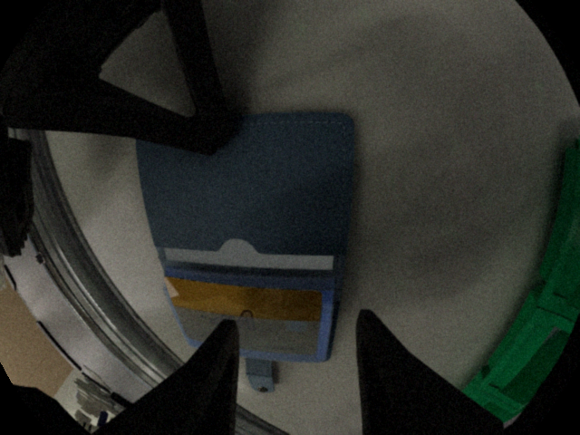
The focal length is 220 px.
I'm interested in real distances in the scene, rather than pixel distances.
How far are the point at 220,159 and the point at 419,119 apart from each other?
0.089 metres

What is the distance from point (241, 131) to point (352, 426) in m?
0.375

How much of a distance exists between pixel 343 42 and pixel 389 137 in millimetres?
46

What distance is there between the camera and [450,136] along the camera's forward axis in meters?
0.080

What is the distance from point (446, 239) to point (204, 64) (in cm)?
13.3

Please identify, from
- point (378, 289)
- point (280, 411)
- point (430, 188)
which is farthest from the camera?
point (280, 411)

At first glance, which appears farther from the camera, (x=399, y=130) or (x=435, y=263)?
(x=435, y=263)

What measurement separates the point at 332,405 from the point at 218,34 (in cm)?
31.2

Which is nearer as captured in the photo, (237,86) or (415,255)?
(237,86)

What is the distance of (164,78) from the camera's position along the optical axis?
8.1cm

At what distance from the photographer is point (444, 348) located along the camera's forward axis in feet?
0.438

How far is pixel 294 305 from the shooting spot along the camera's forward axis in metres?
0.104

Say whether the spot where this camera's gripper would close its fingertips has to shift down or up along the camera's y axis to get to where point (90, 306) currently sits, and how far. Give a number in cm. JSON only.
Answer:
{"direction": "down", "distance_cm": 3.3}

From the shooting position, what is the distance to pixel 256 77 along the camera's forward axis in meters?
0.080

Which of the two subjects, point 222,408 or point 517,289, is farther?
point 517,289

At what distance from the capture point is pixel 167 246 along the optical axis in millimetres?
111

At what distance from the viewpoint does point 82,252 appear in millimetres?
138

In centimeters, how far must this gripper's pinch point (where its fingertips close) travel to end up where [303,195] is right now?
6.1

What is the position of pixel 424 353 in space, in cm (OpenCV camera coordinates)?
(11.0, 11.2, 13.6)

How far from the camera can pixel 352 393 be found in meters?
0.164

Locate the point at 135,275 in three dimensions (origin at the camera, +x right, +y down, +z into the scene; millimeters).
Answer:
(-109, 41, 128)

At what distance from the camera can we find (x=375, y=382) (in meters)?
0.072

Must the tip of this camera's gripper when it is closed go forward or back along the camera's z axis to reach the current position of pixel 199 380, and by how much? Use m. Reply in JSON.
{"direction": "back", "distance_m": 0.043}

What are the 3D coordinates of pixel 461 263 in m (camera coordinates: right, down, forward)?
(0.102, 0.027, 0.103)

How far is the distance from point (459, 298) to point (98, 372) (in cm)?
58.9

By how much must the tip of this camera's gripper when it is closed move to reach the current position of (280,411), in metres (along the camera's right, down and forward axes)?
(-0.012, 0.178, 0.099)

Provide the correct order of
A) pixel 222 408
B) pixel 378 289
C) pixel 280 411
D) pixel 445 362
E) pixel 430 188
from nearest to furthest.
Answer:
pixel 222 408
pixel 430 188
pixel 378 289
pixel 445 362
pixel 280 411
